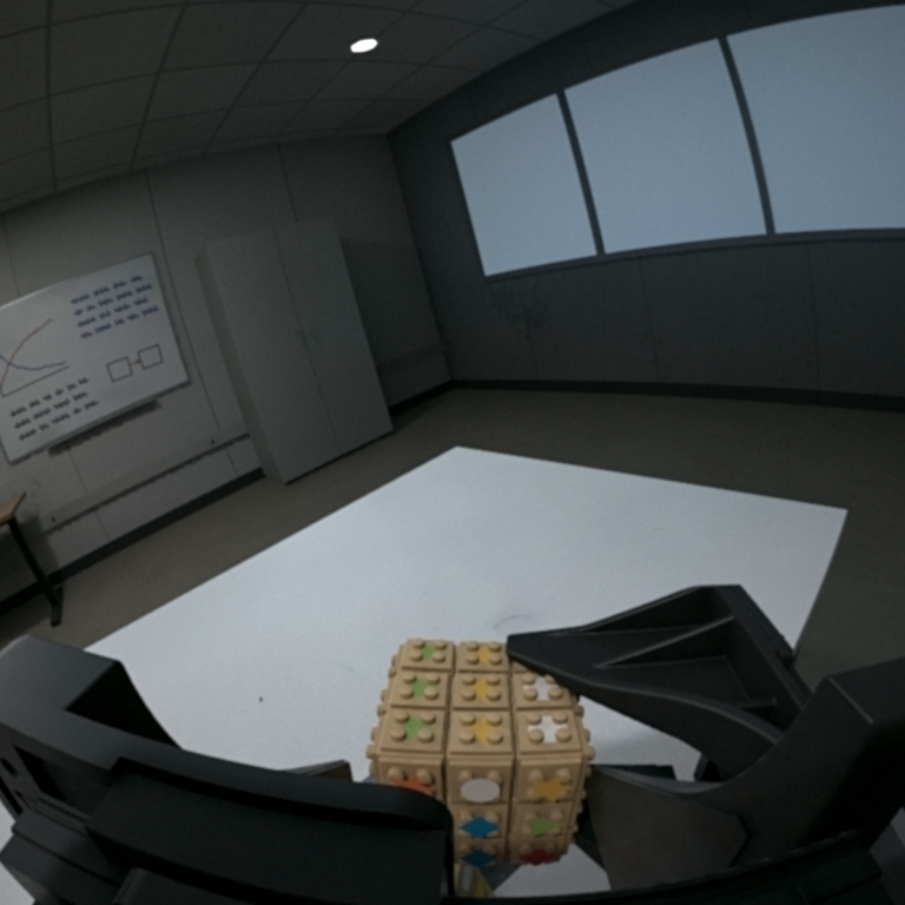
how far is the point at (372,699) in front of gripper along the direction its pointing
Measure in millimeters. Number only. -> 273
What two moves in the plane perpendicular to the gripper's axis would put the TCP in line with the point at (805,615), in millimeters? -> 314 right, 114 down
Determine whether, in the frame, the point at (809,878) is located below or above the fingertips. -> below
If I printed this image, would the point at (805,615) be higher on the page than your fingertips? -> yes
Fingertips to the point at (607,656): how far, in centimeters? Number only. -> 6.0
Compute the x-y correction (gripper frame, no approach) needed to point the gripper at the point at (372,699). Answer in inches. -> 3.9 left, 8.3 down
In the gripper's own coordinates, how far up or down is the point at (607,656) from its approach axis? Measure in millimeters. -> 26 up
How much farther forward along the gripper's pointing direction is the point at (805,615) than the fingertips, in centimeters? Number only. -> 24.5
